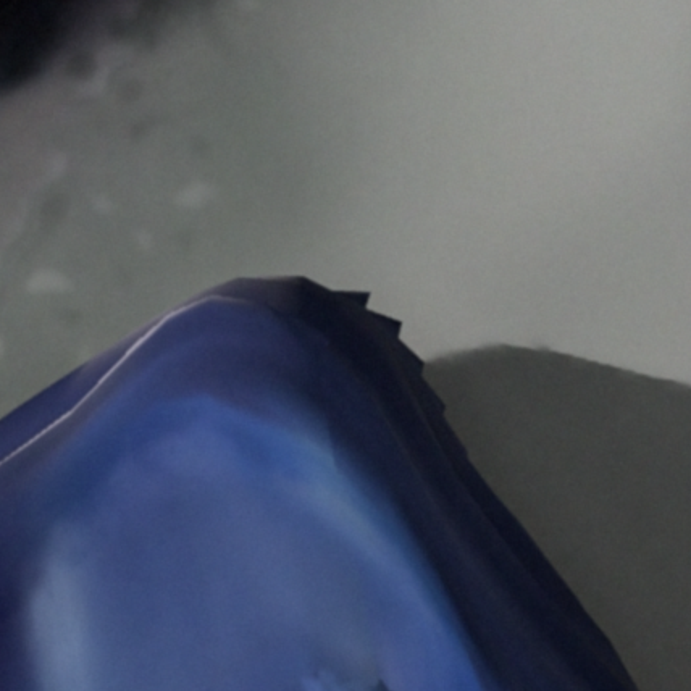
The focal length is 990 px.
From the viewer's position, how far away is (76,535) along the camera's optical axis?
11.6 centimetres

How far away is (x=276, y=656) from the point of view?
11.5cm

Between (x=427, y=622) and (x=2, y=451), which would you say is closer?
(x=427, y=622)

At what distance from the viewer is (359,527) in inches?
4.32

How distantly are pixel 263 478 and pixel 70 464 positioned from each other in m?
0.027

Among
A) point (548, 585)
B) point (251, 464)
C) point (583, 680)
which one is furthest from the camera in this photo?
point (548, 585)

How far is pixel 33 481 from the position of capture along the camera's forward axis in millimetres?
124

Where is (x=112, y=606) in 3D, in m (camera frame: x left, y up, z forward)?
(0.027, -0.030, 0.114)

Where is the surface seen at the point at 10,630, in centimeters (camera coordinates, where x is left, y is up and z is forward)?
(4.0, -3.4, 11.6)

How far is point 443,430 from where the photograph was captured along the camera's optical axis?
173 millimetres

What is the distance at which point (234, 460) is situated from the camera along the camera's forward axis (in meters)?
0.111

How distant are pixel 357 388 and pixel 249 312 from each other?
17 millimetres

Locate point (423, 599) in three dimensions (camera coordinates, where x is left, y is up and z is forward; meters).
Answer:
(-0.009, -0.028, 0.111)

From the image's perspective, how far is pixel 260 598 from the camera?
11.4 centimetres

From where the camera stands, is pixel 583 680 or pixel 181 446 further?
pixel 583 680

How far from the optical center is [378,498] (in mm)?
111

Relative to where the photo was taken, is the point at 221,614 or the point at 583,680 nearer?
the point at 221,614

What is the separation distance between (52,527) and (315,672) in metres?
0.035

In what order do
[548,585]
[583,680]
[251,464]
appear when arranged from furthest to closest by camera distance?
[548,585] > [583,680] > [251,464]

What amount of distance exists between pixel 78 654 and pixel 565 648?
69mm

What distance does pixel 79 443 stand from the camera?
0.122 metres

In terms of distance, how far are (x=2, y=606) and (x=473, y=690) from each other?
0.056 metres
